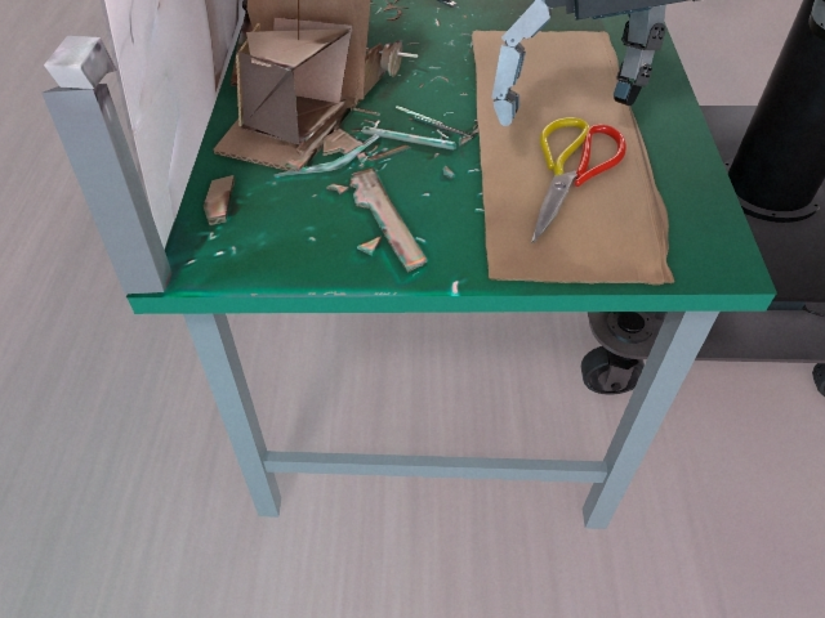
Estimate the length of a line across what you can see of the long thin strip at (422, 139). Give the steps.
True span ≈ 13.4 cm
Opposite edges: (362, 129), (456, 146)
Span in the image = √((456 − 362)² + (146 − 129)²) = 96 px
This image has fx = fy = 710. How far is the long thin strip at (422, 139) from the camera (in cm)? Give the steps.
Distance from the camera = focal length × true span / span in the image = 710 × 13.4 / 96 = 99.1 cm
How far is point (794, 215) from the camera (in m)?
1.320
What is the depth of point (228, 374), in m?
1.028
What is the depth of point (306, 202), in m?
0.915
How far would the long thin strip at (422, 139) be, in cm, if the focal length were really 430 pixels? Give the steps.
Distance from the camera = focal length × true span / span in the image = 430 × 13.4 / 96 = 60.0 cm
